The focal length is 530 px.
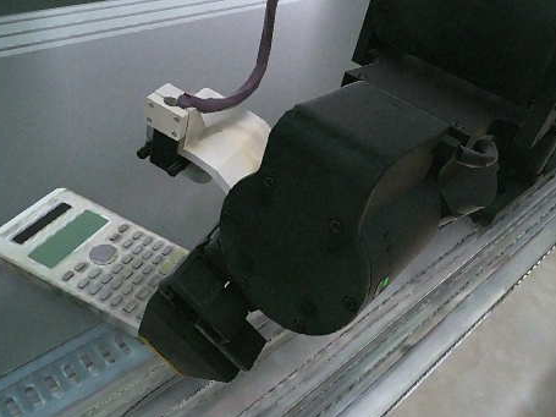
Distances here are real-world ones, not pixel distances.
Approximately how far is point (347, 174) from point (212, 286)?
5.52 inches

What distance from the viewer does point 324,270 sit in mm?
155

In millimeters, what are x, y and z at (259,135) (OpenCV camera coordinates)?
(-10, -40, 288)

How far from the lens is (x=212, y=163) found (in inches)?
10.29

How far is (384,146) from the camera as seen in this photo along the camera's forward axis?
0.146m

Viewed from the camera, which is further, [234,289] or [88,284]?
[88,284]

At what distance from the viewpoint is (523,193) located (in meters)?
0.522

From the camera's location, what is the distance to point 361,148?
0.143m

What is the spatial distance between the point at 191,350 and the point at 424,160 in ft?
0.531

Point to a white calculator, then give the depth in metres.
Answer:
(97, 239), 0.413 metres

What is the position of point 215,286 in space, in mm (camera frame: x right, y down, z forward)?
(-30, 39, 262)

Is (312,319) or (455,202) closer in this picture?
(312,319)

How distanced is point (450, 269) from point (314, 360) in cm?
15.8

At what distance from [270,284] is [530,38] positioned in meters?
0.115

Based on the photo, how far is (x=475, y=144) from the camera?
0.205m

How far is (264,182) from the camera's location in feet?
0.518

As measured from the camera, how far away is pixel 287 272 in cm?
16.5

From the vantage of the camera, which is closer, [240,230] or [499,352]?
[240,230]
